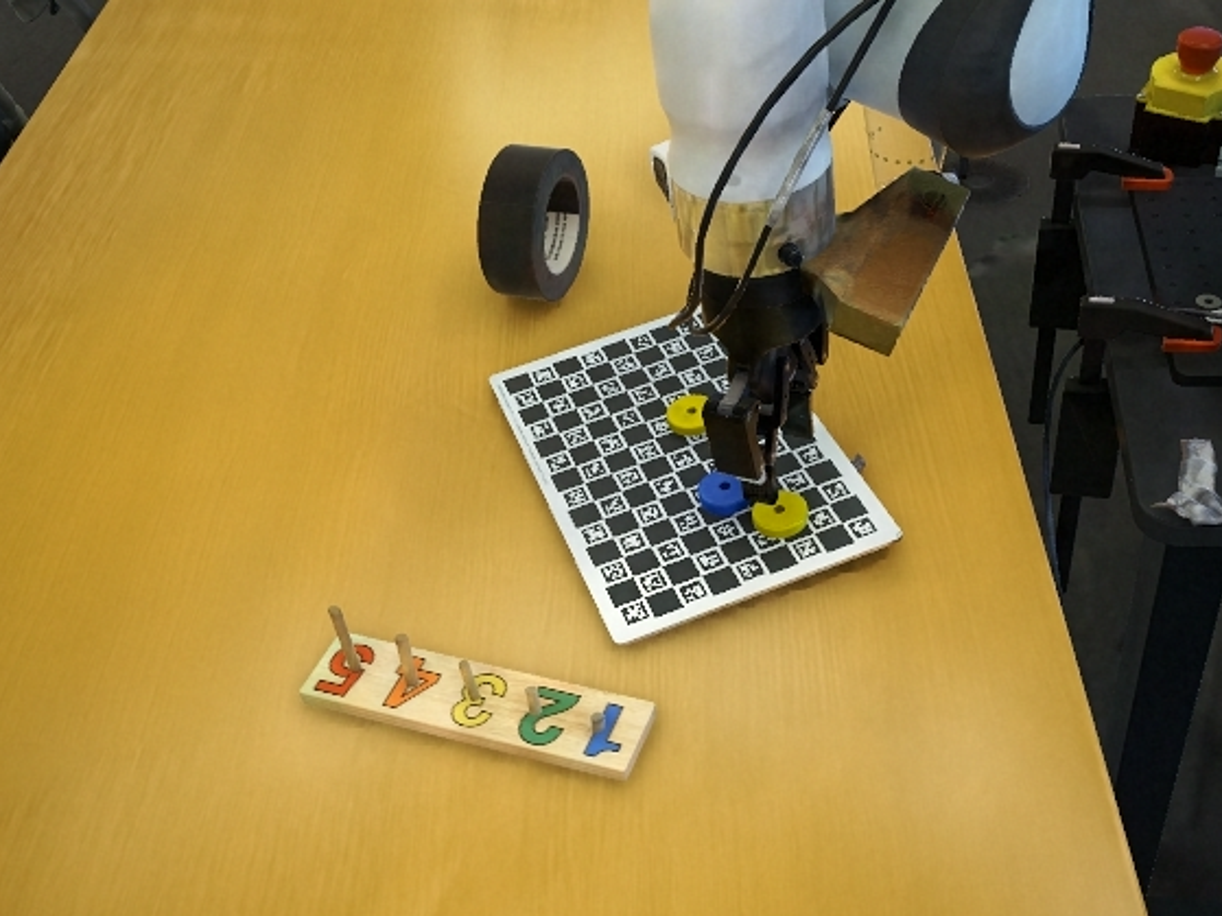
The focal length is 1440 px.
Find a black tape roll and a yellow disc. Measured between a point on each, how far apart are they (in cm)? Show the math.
Black tape roll: at (536, 263), depth ≈ 112.9 cm
Yellow disc: at (774, 525), depth ≈ 94.2 cm
Offset across the image ≈ 27.0 cm
Depth offset = 112.9 − 94.2 = 18.7 cm
Straight-line distance = √(offset across the image² + depth offset²) = √(27.0² + 18.7²) = 32.8 cm
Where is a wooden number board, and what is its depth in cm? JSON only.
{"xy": [600, 731], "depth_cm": 84.5}
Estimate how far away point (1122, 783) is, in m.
1.518
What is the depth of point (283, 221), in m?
1.315
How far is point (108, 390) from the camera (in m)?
1.143
